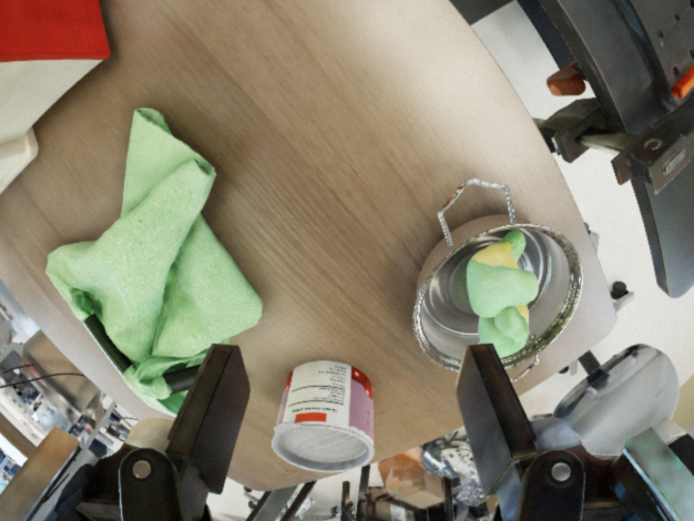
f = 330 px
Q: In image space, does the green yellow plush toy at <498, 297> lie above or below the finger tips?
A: Above.
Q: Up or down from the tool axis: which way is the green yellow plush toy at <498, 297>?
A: Down.
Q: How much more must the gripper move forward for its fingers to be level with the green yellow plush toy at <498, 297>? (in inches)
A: Around 1.8 inches.
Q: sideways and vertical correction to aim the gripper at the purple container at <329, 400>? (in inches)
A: 0.6 inches left and 3.8 inches down.
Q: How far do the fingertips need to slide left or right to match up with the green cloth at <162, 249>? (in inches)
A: 3.8 inches left.
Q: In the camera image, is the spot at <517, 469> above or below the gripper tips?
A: Below.
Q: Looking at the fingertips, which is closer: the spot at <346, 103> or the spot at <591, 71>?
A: The spot at <346, 103>.
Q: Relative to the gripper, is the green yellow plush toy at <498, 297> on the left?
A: No.
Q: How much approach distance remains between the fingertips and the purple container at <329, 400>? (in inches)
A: Around 2.3 inches.
